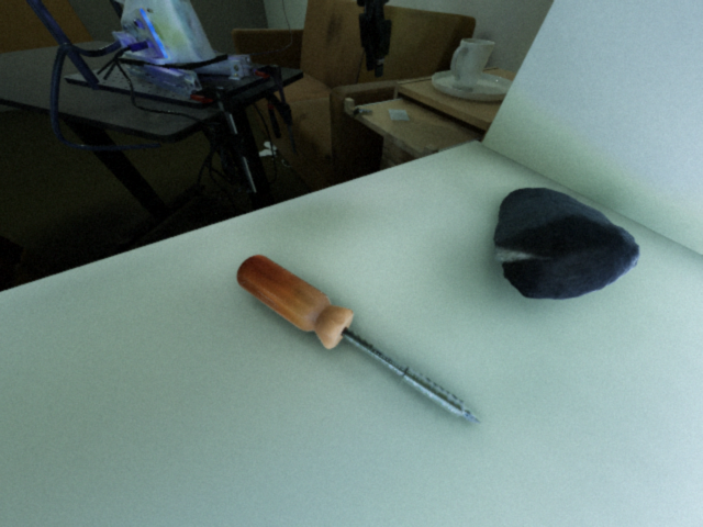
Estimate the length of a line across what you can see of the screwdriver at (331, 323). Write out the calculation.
Physical size ≈ 16.9 cm
Opposite edges: (244, 261), (460, 415)
Apparent size = sqrt((460 - 244)^2 + (415 - 261)^2) = 265 px
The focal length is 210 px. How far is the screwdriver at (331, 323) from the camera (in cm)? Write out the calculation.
Distance = focal length * physical size / apparent size = 210 * 16.9 / 265 = 13.4 cm
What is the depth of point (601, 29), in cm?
21.7
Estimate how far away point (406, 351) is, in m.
0.152
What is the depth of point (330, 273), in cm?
18.9
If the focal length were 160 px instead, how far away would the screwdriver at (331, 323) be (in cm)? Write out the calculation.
Distance = focal length * physical size / apparent size = 160 * 16.9 / 265 = 10.2 cm
